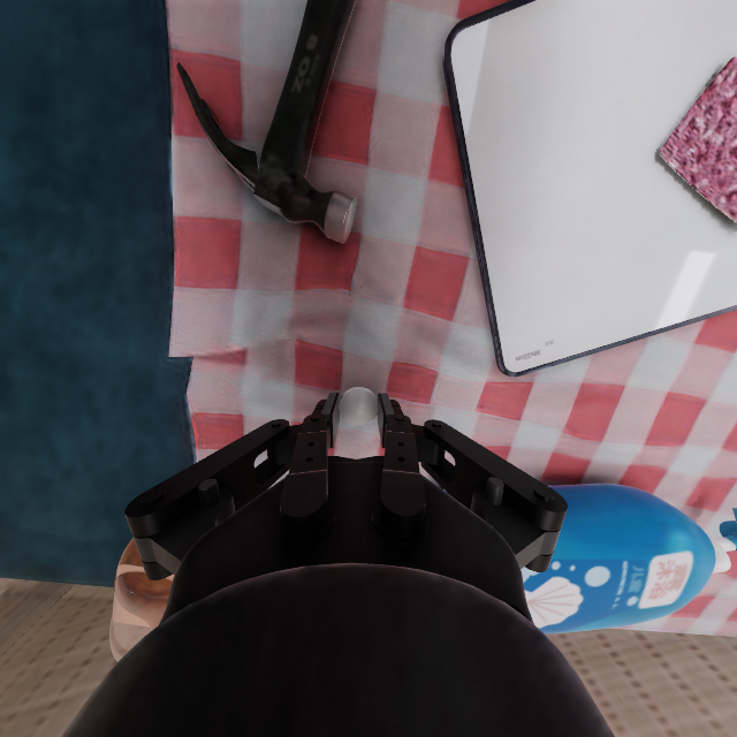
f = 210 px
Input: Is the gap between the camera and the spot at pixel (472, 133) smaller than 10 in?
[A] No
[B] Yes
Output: [B]
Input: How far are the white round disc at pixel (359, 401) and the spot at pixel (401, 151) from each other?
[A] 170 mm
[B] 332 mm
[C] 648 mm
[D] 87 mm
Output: [A]
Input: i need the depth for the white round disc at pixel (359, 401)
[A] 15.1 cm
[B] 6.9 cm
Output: [A]
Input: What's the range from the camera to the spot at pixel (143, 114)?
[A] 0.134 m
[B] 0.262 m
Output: [A]
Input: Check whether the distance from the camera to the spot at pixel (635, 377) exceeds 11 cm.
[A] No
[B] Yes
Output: [B]
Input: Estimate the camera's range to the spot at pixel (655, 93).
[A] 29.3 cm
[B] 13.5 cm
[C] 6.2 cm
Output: [B]
